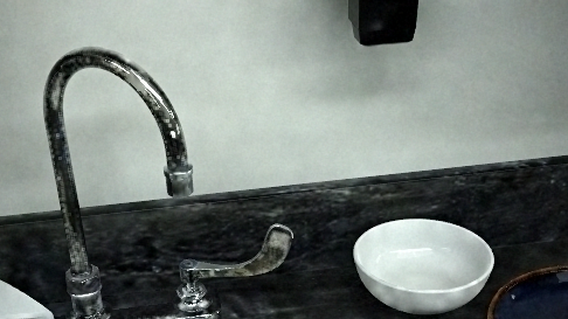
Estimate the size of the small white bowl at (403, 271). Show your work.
True size ≈ 13.1 cm
Opposite edges: (356, 266), (492, 266)
Size in pixels = 492 − 356 = 136 px
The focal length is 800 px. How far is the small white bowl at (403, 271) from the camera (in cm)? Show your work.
Depth = focal length × true size / size in pixels = 800 × 13.1 / 136 = 77.1 cm
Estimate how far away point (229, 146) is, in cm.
80.3
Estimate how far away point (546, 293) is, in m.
0.803
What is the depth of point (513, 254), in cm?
88.8
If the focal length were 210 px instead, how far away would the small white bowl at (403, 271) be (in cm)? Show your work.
Depth = focal length × true size / size in pixels = 210 × 13.1 / 136 = 20.2 cm
